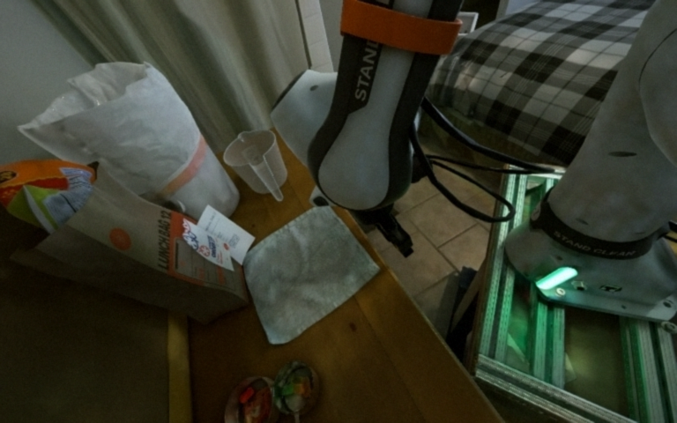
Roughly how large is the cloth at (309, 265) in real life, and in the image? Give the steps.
Real size ≈ 23.2 cm
Opposite edges: (255, 306), (352, 234)
Size in pixels = √((352 - 255)² + (306 - 234)²) = 121 px
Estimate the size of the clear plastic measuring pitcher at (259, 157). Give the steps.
Real size ≈ 16.2 cm
Opposite edges: (238, 136), (284, 182)
Size in pixels = √((284 - 238)² + (182 - 136)²) = 65 px
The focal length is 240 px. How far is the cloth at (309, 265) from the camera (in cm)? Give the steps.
Distance = focal length × real size / size in pixels = 240 × 23.2 / 121 = 46.0 cm
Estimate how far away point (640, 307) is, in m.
0.362
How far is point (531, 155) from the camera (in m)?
1.164
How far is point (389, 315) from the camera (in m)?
0.394
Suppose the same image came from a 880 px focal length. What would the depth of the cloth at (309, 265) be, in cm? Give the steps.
Distance = focal length × real size / size in pixels = 880 × 23.2 / 121 = 168.7 cm
